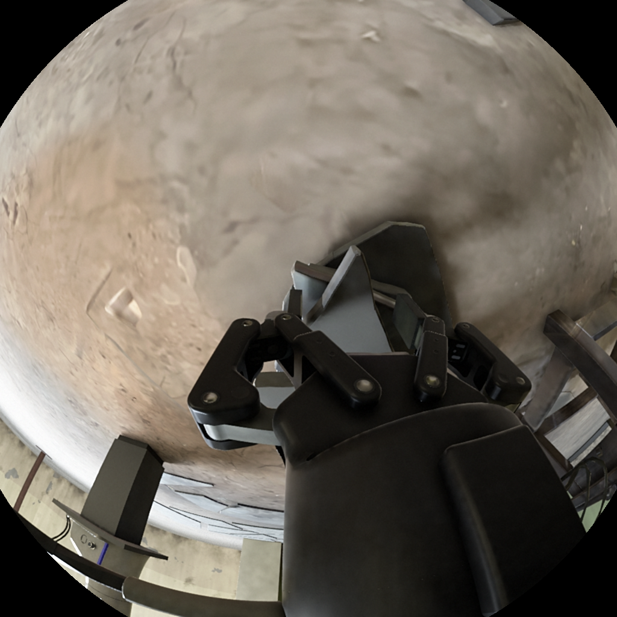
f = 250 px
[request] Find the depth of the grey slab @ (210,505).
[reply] 72.0 centimetres or so.
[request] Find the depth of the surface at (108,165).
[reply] 16.9 centimetres or so.
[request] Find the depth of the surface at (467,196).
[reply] 18.6 centimetres or so.
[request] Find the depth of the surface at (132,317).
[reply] 26.4 centimetres or so.
